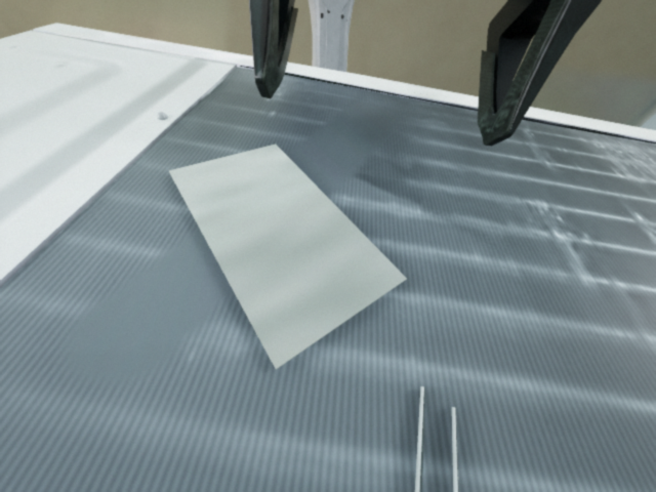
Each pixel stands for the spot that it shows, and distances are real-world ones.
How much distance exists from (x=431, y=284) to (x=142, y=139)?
0.470 ft

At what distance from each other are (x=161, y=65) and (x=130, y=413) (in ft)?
0.69

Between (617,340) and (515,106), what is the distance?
0.298 feet

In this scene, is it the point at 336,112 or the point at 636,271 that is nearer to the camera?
the point at 636,271

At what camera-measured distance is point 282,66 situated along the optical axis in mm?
108

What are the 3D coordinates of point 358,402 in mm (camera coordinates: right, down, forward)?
(8, 40, 64)

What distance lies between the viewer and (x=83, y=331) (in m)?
0.07

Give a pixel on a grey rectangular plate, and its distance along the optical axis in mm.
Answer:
[271, 240], 88 mm

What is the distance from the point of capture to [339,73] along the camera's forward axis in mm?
202

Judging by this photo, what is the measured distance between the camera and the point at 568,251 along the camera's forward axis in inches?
4.24

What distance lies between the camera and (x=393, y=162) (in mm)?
135

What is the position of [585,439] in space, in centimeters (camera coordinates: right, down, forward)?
(6.7, 5.0, 6.5)

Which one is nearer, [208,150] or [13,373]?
[13,373]

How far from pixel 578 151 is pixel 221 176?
9.02 inches

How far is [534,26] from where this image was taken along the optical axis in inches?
4.69

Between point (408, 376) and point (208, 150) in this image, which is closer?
point (408, 376)

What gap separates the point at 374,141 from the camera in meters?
0.15

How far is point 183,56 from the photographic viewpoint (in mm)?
186

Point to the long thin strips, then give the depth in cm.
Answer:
[421, 433], 5.8 cm
